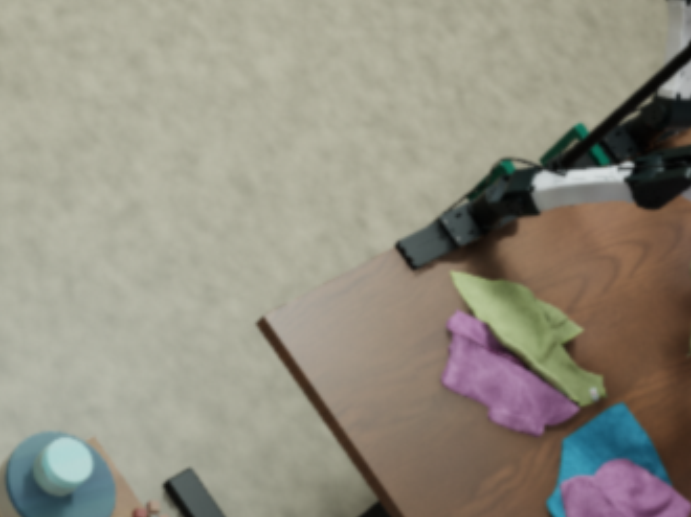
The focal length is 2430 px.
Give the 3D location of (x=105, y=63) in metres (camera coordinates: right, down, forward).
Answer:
(-0.525, -0.426, 5.331)

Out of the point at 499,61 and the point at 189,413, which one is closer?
the point at 189,413

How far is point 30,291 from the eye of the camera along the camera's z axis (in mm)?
4927

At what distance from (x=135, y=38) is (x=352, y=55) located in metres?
0.577

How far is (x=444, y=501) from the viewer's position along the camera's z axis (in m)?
4.216

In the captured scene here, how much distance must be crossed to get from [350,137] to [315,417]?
771mm

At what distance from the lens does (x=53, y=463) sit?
3.687 m

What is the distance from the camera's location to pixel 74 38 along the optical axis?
209.51 inches

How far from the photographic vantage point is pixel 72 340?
4.919 metres

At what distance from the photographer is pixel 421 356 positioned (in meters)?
4.355

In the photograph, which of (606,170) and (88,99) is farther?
(88,99)

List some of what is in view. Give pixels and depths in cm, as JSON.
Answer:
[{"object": "purple cloth", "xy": [591, 513], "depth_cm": 432.3}, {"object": "green cloth", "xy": [539, 340], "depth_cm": 449.2}, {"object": "round container lid", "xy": [78, 513], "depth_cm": 372.9}]

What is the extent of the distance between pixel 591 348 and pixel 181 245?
103.3 cm

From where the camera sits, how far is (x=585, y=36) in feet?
20.239

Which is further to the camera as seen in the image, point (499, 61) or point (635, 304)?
point (499, 61)

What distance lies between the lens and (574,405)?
14.647 ft

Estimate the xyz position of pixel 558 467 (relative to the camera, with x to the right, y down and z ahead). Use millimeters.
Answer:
(384, 378, 4385)

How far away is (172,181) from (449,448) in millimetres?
1234
